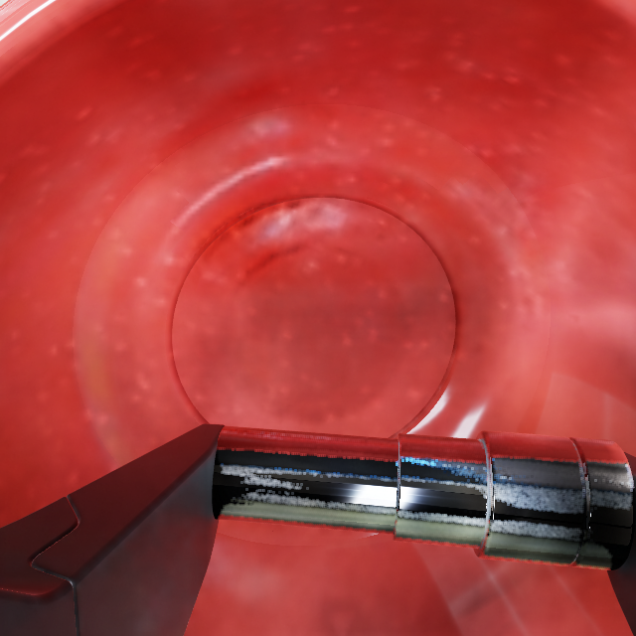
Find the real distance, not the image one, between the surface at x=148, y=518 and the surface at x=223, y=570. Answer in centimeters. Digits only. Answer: 9.5
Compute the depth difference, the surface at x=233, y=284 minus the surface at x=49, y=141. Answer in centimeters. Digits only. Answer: 4.5
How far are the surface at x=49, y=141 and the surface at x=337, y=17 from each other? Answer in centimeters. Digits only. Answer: 4.9
